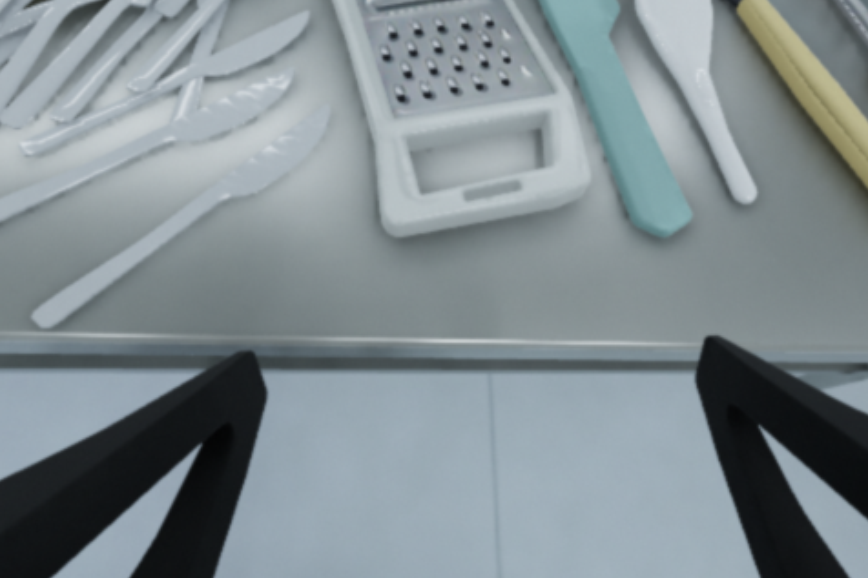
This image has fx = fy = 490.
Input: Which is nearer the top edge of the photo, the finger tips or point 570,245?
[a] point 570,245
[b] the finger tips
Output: a
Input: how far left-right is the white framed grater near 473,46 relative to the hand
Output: 0.4 centimeters left
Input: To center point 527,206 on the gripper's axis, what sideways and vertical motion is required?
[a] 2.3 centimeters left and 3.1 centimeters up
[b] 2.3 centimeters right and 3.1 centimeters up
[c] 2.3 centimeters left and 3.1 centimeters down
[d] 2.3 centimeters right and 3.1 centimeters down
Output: d
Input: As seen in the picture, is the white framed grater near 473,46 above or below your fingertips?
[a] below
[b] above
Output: b
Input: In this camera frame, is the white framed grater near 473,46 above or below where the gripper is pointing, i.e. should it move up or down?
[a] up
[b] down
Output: a
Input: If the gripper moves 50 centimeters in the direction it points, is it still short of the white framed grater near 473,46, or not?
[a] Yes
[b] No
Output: b
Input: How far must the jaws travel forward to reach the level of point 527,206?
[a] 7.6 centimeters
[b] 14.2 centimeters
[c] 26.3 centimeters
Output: b
